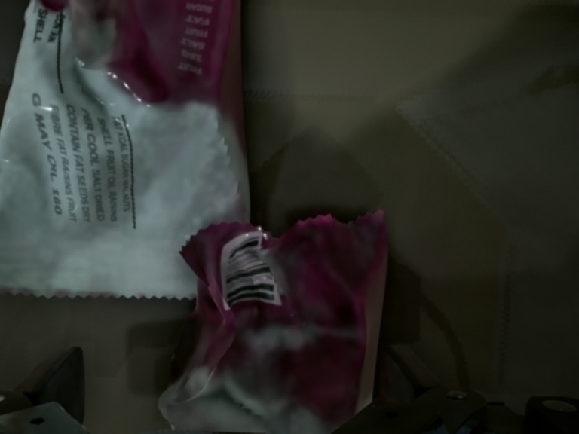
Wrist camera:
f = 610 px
Let me know the depth of pixel (347, 117). Answer: 7.1 inches
how far apart pixel (485, 259) and pixel (563, 411) Answer: 2.9 inches
Is pixel (485, 259) nearer the camera than pixel (563, 411), or is it the reverse? Answer: pixel (563, 411)
Using depth, how far is pixel (142, 381) from pixel (160, 156)? Answer: 2.9 inches
Please give distance of pixel (347, 117) from pixel (222, 163). Answer: 1.6 inches
distance from camera to pixel (160, 156)? Answer: 6.1 inches
distance from camera to pixel (142, 381)? Answer: 7.3 inches
What's the range from the camera to pixel (222, 163)? Answer: 6.4 inches
